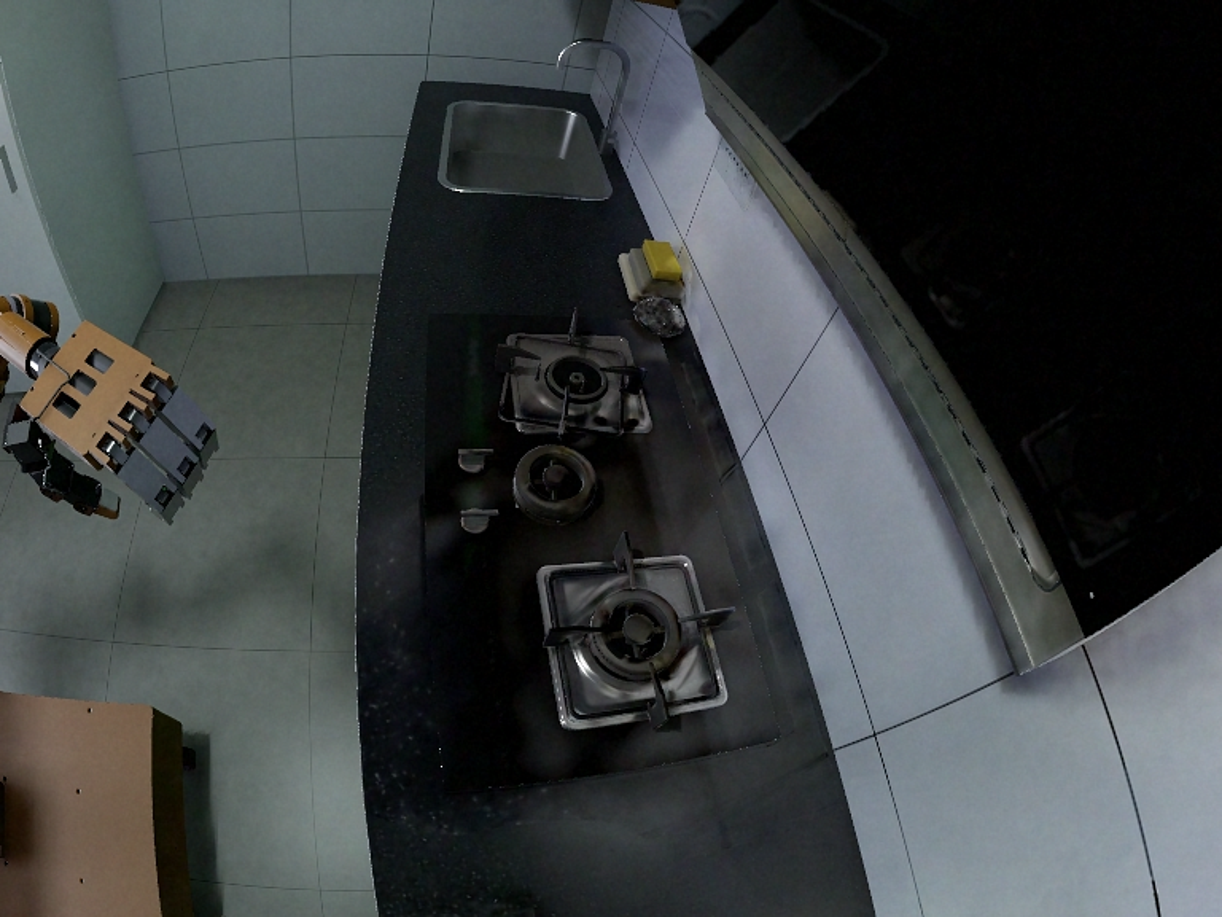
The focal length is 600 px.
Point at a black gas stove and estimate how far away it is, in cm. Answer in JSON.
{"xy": [642, 495], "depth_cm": 81.8}
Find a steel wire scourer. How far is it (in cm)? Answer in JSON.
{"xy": [657, 323], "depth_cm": 101.3}
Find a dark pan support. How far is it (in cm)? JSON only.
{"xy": [719, 618], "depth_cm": 68.6}
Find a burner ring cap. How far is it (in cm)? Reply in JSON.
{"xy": [621, 597], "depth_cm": 67.5}
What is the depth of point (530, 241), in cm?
113.5
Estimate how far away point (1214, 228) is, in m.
0.107
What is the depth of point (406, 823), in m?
0.515
